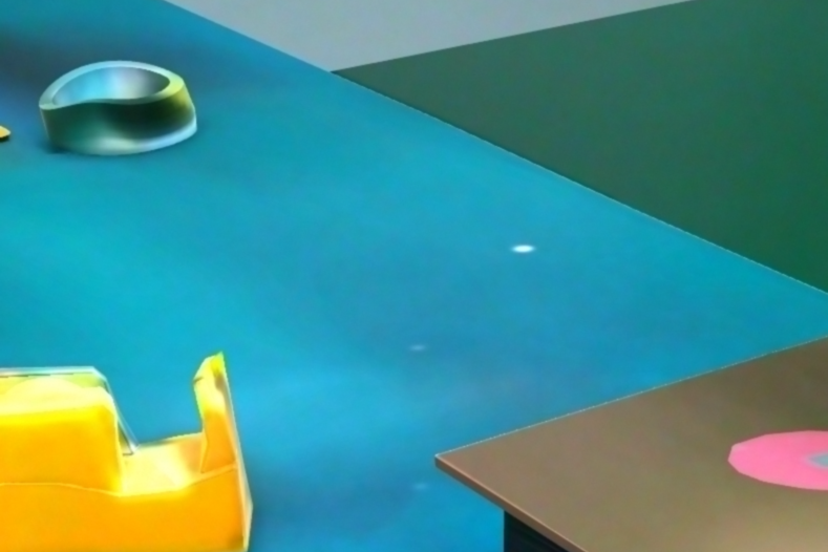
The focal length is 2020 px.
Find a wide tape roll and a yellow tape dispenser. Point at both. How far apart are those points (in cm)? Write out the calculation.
Wide tape roll: pixel (104, 110), depth ≈ 152.6 cm
Yellow tape dispenser: pixel (168, 494), depth ≈ 89.8 cm
Gap in the image plane ≈ 31.9 cm
Depth gap = 152.6 − 89.8 = 62.8 cm
Total distance = √(gap in the image plane² + depth gap²) = √(31.9² + 62.8²) = 70.4 cm
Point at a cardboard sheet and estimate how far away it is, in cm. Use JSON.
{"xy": [598, 486], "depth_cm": 79.8}
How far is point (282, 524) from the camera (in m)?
0.948
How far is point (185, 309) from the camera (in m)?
1.221
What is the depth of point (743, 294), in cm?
120.3
